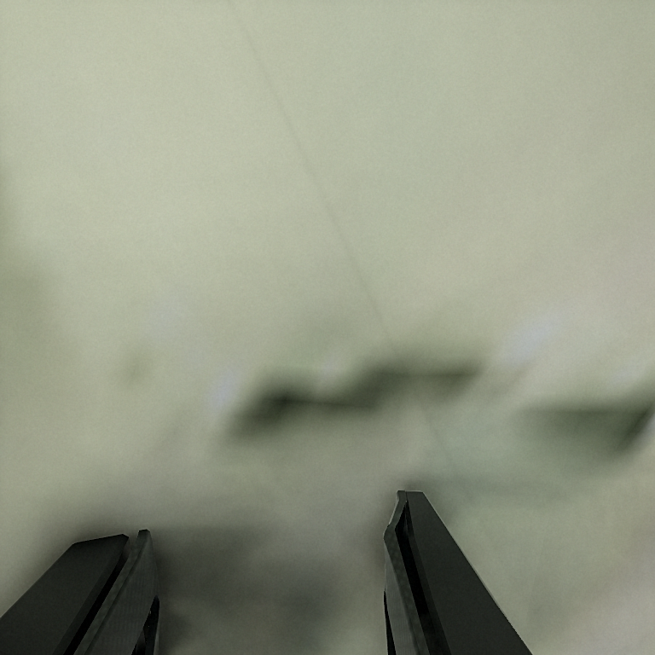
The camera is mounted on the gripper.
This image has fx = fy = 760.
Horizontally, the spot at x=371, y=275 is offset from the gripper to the right.
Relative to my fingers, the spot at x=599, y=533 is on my right.
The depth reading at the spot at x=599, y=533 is four inches.
